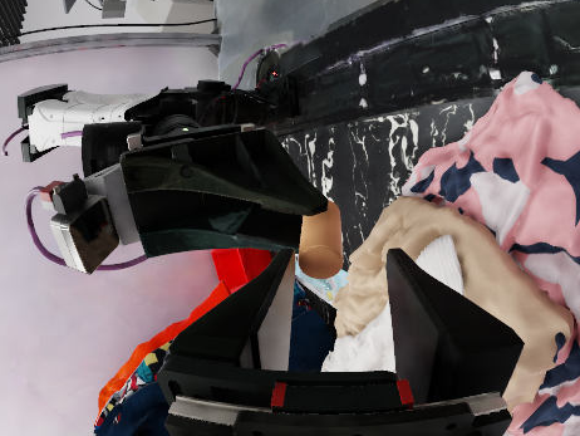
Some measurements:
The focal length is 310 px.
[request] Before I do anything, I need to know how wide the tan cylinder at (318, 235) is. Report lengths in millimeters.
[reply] approx. 19 mm
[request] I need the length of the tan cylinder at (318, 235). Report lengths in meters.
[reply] approx. 0.033 m
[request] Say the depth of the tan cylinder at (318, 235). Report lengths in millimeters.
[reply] approx. 139 mm
